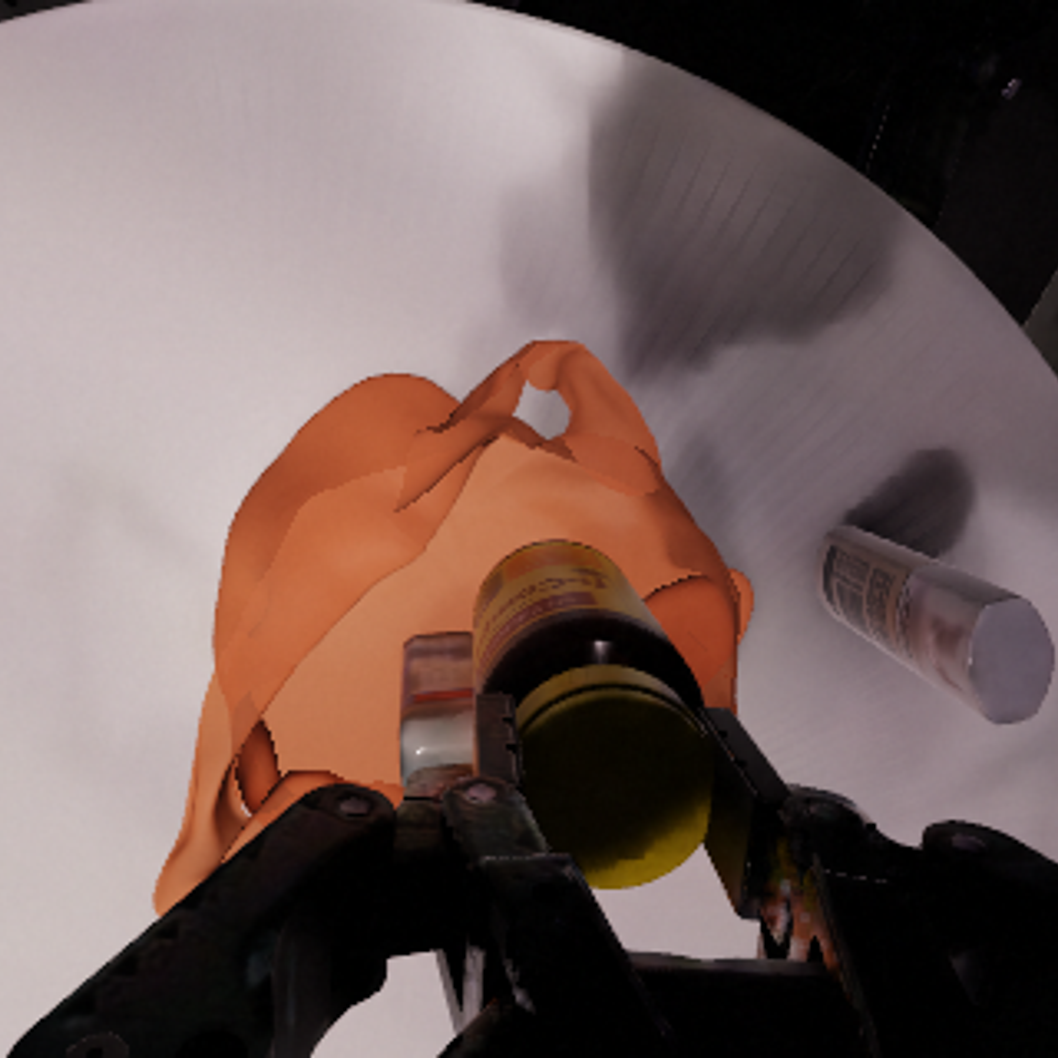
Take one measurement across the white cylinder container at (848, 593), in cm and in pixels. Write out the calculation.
Real size ≈ 4.2 cm
Opposite edges: (856, 630), (891, 542)
Size in the image = √((891 − 856)² + (630 − 542)²) = 95 px
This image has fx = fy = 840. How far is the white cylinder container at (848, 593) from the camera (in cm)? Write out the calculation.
Distance from the camera = focal length × real size ÷ size in the image = 840 × 4.2 ÷ 95 = 37.1 cm
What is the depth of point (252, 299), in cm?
36.8
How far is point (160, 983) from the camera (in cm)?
8.2
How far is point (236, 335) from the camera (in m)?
0.371
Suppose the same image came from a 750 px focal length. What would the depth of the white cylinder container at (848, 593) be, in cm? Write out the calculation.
Distance from the camera = focal length × real size ÷ size in the image = 750 × 4.2 ÷ 95 = 33.2 cm
